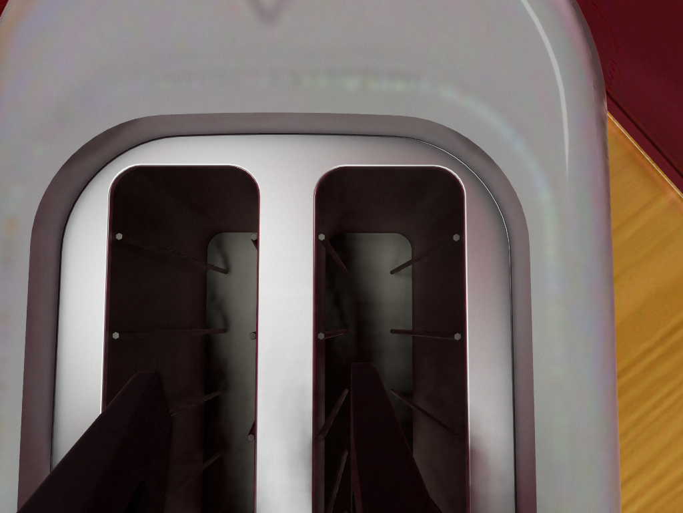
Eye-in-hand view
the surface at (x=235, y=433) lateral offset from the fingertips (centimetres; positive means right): -2.4
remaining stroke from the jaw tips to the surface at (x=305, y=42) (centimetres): 6.1
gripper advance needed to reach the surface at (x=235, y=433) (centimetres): 7.4
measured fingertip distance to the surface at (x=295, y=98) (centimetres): 5.7
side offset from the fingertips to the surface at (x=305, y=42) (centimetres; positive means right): 0.6
